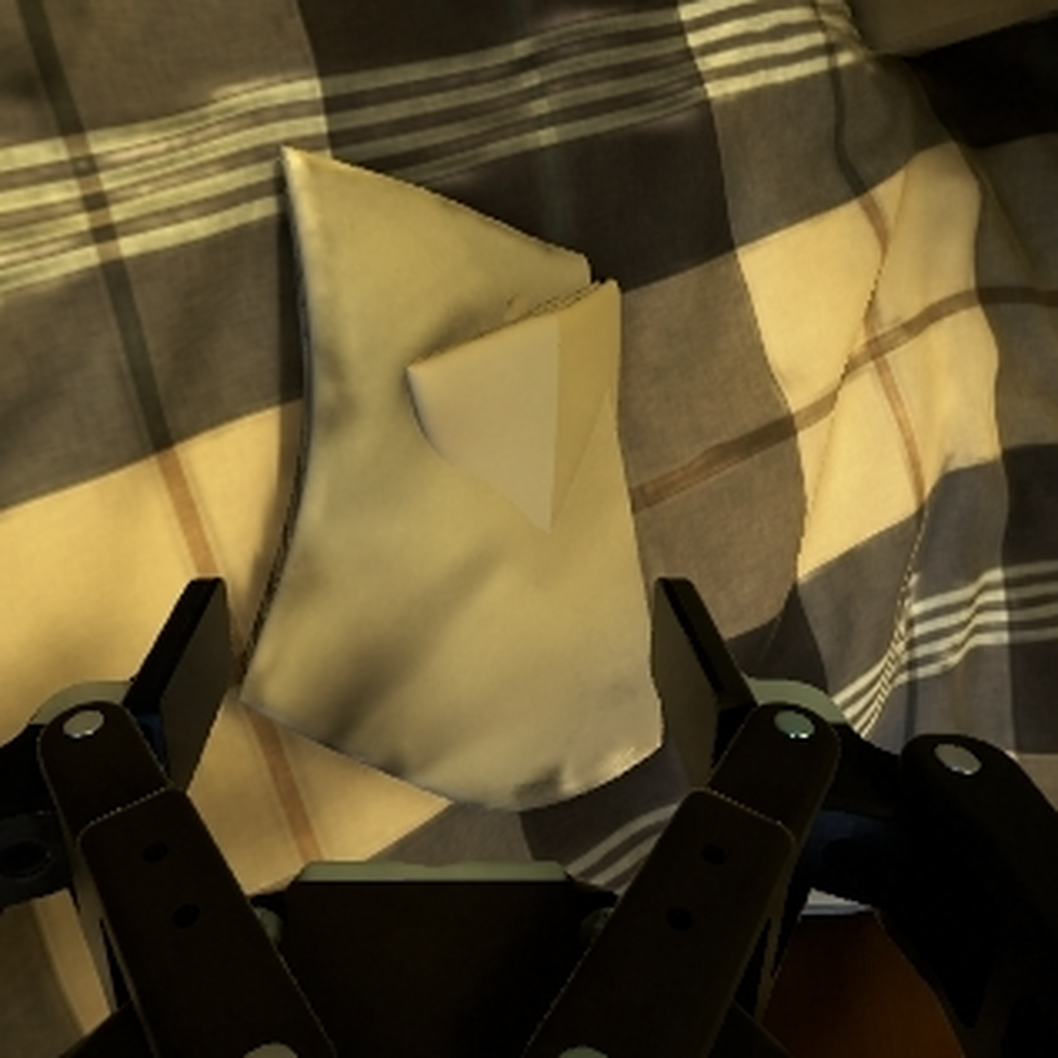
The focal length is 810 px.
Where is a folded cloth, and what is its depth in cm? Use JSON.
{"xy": [378, 612], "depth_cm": 25.1}
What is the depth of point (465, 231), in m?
0.273
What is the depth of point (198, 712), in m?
0.135
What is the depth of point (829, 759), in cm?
10.3
